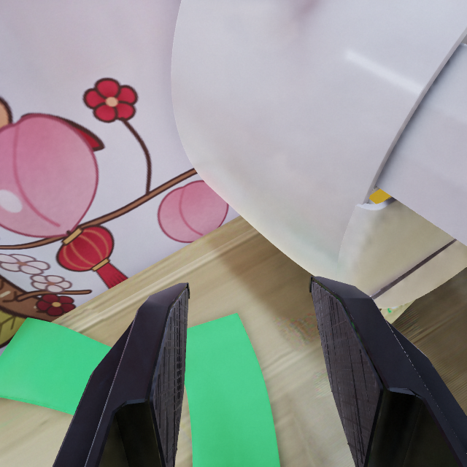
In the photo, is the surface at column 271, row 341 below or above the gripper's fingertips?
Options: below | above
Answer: below
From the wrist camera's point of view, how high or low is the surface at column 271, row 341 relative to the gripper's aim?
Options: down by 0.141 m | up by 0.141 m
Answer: down by 0.141 m
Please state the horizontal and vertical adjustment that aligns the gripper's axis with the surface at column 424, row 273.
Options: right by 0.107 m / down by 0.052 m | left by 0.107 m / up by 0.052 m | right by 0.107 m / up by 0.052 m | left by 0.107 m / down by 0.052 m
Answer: right by 0.107 m / down by 0.052 m
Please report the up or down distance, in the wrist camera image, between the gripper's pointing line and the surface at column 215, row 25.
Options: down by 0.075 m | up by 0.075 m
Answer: up by 0.075 m
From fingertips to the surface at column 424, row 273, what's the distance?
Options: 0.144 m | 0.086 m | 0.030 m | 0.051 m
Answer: 0.144 m
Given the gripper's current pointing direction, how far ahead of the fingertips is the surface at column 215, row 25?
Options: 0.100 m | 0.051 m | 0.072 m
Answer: 0.100 m
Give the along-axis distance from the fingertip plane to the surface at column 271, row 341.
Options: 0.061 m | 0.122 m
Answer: 0.122 m
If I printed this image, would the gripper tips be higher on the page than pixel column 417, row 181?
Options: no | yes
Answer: no
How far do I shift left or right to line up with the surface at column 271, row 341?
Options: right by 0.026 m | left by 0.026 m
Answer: right by 0.026 m
